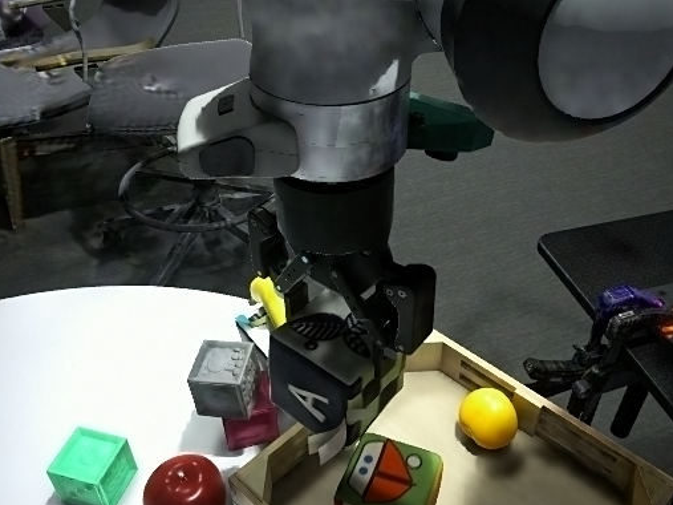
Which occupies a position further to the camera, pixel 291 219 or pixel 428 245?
pixel 428 245

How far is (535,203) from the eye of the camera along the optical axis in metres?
2.318

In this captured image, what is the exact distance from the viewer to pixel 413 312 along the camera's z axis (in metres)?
0.399

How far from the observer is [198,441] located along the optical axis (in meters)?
0.689

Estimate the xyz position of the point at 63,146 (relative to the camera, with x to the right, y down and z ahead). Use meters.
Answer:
(-0.901, -0.348, 2.169)

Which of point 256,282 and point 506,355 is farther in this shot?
point 506,355

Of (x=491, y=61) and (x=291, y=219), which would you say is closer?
(x=491, y=61)

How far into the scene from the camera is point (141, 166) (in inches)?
82.10

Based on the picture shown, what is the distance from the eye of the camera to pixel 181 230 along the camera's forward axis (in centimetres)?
181.9

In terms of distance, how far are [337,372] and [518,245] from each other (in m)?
1.792

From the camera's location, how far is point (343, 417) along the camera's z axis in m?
0.463

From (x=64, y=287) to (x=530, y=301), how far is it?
1419 millimetres

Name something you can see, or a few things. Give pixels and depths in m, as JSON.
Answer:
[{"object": "grey block", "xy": [215, 383], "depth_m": 0.612}, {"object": "yellow orange toy peach", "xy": [498, 419], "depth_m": 0.641}, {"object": "red toy fruit", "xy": [199, 484], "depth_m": 0.569}, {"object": "colourful picture block", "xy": [394, 489], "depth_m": 0.548}, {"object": "green block", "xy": [88, 477], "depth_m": 0.600}]

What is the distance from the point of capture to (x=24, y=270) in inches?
82.25

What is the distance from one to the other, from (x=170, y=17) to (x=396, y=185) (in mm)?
963

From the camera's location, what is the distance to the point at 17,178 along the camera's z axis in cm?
216.4

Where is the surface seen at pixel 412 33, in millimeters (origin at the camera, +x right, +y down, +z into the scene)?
(39, -112, 335)

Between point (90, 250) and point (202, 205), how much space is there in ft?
1.448
